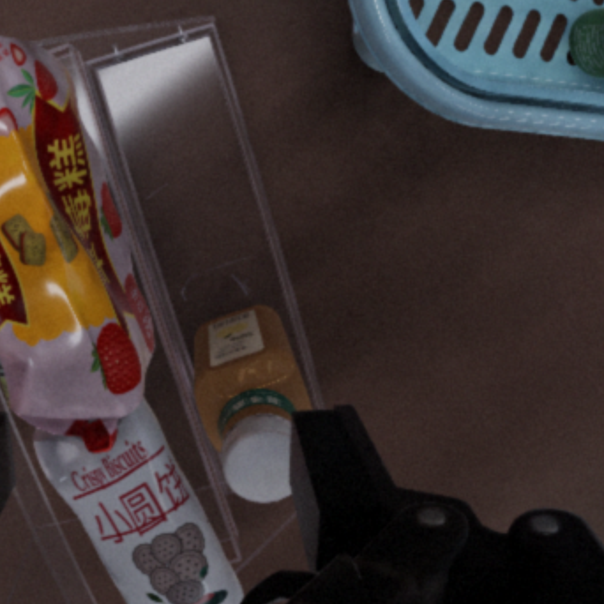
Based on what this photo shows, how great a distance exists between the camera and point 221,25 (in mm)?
411

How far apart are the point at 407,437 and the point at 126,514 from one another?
26.0 centimetres

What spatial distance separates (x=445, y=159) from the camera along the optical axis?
1.487 feet

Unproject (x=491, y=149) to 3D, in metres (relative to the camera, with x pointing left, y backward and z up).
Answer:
(-0.132, -0.456, 0.103)

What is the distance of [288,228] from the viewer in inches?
17.71

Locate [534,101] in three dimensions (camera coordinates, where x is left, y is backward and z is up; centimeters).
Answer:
(-10.3, -28.2, 8.5)

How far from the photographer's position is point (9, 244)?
0.820 ft

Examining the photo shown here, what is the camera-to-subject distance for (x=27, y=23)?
392mm

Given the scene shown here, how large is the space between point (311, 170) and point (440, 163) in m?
0.089

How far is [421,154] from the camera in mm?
450

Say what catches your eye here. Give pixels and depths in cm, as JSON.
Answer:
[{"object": "juice bottle", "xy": [251, 377], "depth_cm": 35.0}]

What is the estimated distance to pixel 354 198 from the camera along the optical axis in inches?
17.76

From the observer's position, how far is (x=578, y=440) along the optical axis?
52.5cm
